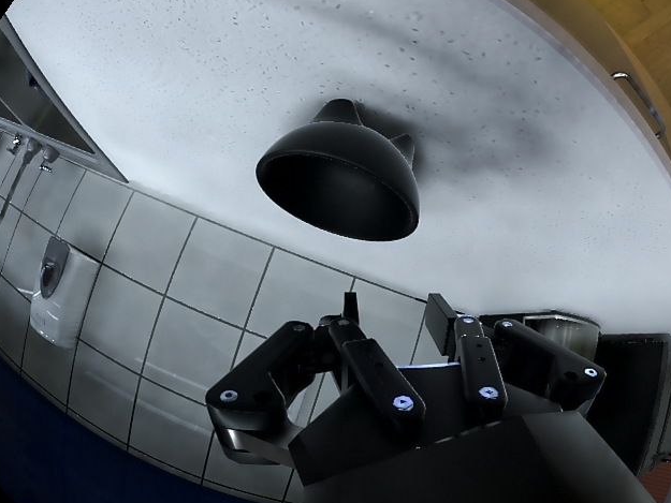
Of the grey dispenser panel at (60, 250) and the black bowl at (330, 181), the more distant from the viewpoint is the grey dispenser panel.
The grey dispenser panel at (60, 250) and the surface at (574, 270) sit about 36in from each other.
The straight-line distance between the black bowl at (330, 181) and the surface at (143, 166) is 16in.
